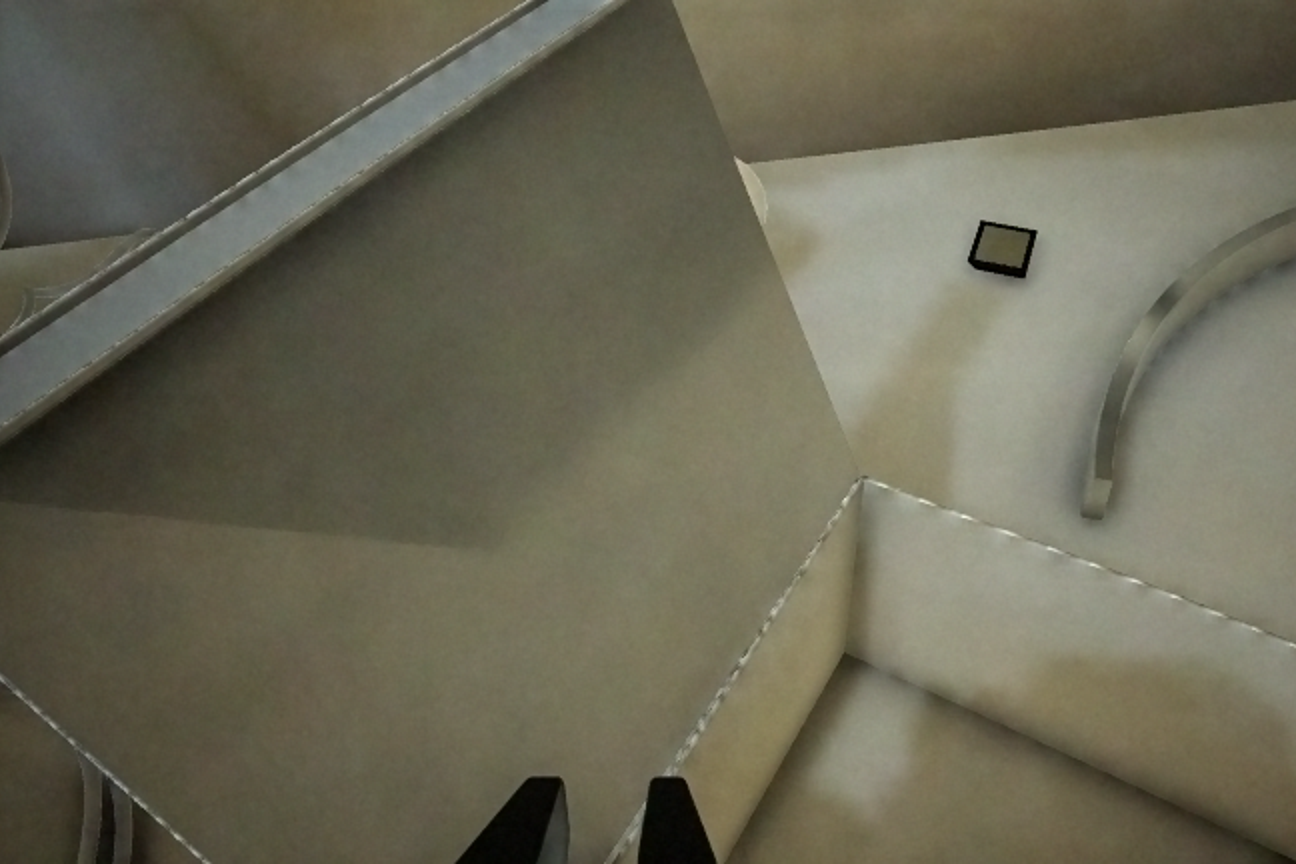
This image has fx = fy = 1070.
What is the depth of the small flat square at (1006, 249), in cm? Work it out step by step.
Actual span ≈ 2.4 cm
Edges: (974, 243), (1031, 255)
Span in the image = √((1031 - 974)² + (255 - 243)²) = 58 px
Depth = focal length · actual span / span in the image = 1070 · 2.4 / 58 = 44.3 cm
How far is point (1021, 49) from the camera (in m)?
0.504
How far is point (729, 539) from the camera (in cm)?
21.8
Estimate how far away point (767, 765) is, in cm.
27.3
